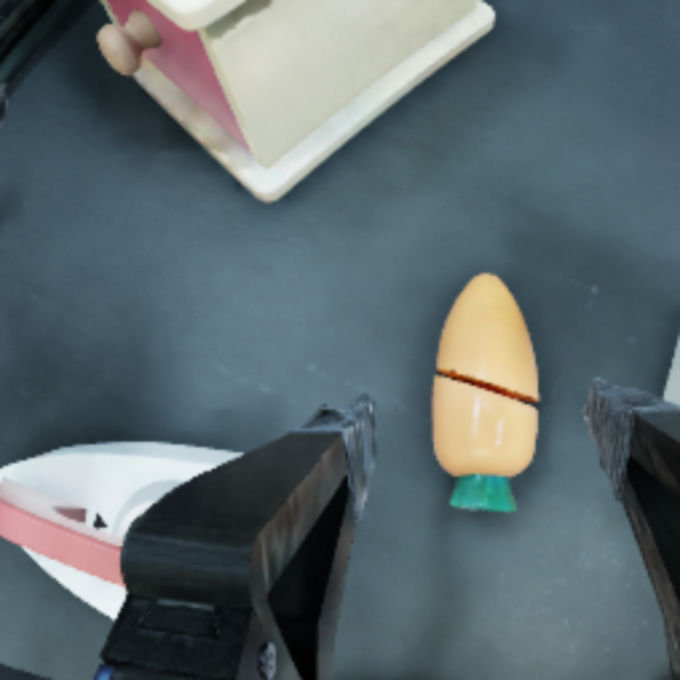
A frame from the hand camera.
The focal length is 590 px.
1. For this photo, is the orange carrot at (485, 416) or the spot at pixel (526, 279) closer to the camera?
The orange carrot at (485, 416).
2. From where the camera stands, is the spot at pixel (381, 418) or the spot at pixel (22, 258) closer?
The spot at pixel (381, 418).
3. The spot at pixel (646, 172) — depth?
229mm.
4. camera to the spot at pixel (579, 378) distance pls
209mm.
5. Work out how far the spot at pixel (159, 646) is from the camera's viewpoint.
67mm.
